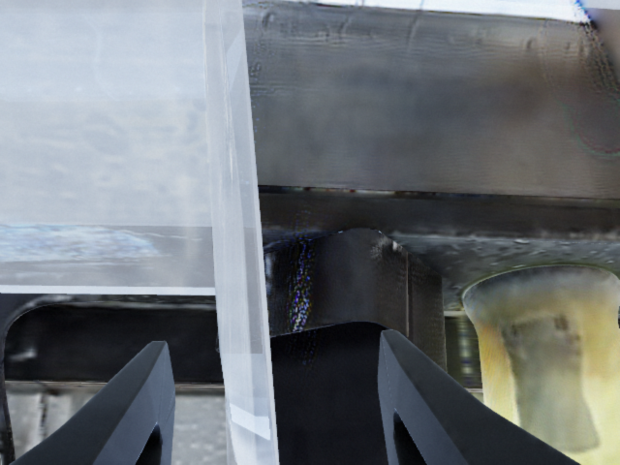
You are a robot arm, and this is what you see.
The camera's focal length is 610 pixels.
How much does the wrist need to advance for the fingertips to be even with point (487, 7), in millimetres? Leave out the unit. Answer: 247
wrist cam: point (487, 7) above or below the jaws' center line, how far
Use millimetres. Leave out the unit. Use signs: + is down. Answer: -17
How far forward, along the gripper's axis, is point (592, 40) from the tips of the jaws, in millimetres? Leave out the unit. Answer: 247
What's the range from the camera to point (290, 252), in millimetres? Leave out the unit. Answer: 292
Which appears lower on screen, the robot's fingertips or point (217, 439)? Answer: point (217, 439)
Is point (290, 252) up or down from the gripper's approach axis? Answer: down
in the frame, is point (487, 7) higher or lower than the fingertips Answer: higher
